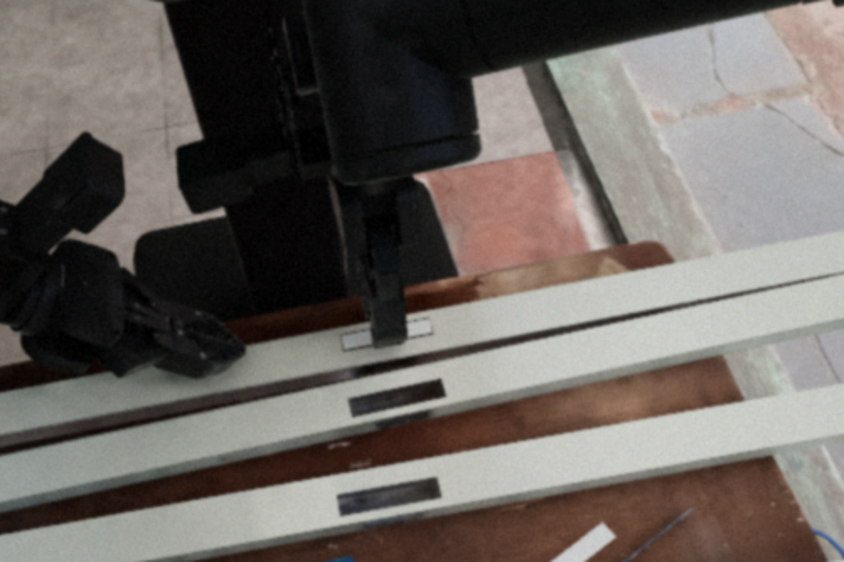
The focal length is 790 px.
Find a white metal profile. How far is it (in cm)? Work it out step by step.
Pixel: (472, 386)
Opposite edges: (369, 375), (380, 428)
Apparent size = sqrt((380 - 369)**2 + (428 - 375)**2) = 54 px
Actual size ~ 4.4 cm
Distance = focal length * actual size / apparent size = 790 * 4.4 / 54 = 64.4 cm
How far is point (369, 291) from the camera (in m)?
0.585
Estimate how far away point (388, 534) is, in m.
0.597
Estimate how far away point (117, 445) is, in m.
0.625
